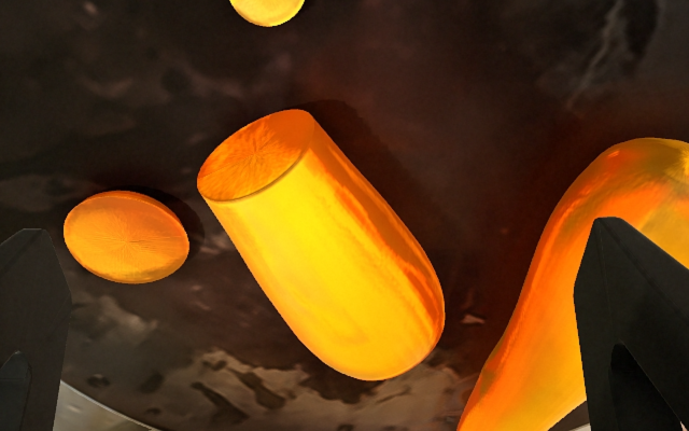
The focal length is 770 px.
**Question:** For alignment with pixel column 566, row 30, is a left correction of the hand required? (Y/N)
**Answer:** N

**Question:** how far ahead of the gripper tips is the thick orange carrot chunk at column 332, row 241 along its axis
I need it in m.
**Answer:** 0.10 meters

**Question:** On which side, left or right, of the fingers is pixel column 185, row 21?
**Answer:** Left

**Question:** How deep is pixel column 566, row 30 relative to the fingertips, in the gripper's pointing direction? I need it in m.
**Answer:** 0.15 meters

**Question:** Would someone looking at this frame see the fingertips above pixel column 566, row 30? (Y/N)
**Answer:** N

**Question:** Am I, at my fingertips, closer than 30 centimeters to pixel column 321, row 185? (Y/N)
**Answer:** Y

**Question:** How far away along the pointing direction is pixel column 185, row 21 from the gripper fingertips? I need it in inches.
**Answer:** 6 inches

